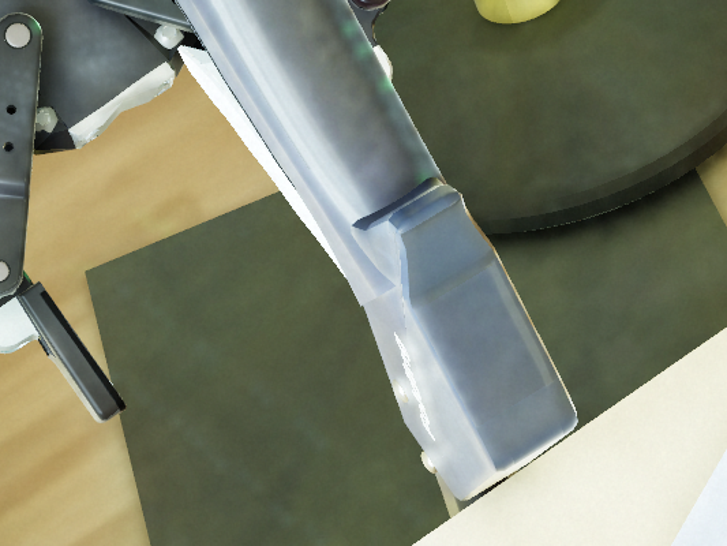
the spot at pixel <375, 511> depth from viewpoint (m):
1.54
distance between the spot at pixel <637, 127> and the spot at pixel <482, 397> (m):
1.22
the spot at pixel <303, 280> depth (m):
1.70
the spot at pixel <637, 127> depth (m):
1.65
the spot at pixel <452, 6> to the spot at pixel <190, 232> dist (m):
0.23
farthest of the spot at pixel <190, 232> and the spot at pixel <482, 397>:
spot at pixel <190, 232>
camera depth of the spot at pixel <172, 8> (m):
0.64
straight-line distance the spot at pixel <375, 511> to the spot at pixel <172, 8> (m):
0.92
